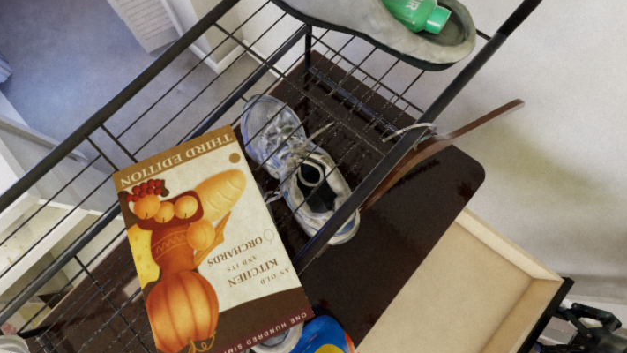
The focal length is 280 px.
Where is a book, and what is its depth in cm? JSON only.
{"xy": [183, 209], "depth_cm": 27.1}
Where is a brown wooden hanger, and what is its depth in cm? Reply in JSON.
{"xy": [406, 163], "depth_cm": 36.9}
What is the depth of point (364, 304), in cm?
54.0
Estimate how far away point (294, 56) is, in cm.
133.1
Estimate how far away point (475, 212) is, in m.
1.172
